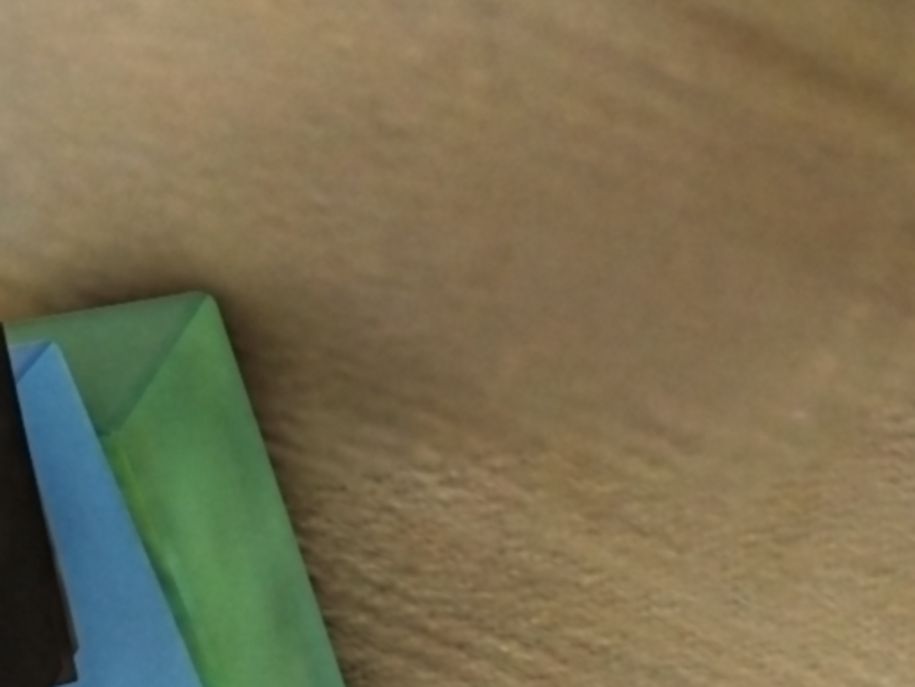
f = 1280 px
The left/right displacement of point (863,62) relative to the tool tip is 3 cm to the right.
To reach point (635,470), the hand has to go right.
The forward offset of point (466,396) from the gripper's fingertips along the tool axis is 6 cm.
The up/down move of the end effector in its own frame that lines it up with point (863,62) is 1 cm up.
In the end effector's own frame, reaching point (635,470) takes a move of 1 cm to the right, 3 cm down and 6 cm forward.
